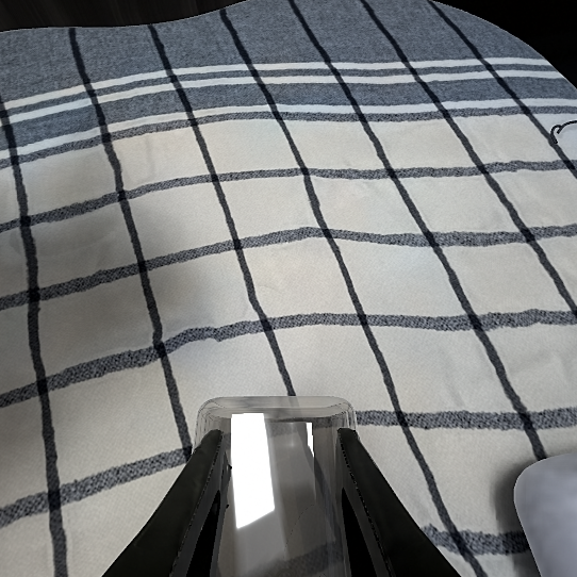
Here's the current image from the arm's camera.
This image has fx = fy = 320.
Input: Given point (x=103, y=188) and point (x=574, y=470), return the one farther from the camera. Return JSON.
Output: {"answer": "point (x=103, y=188)"}
Input: Camera-to-point (x=399, y=515) range? Measure in millimeters. Return JSON.
Output: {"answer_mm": 61}
Input: For this photo, is point (x=48, y=267) or point (x=336, y=15) closer to the camera? Return JSON.
Output: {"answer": "point (x=48, y=267)"}
Input: Which one is farther, camera-wise: point (x=460, y=35) or point (x=195, y=129)? Return JSON.
Output: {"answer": "point (x=460, y=35)"}
Input: Point (x=48, y=267) to point (x=399, y=515), how far? Measure in millimeters. Return JSON.
Output: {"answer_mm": 212}
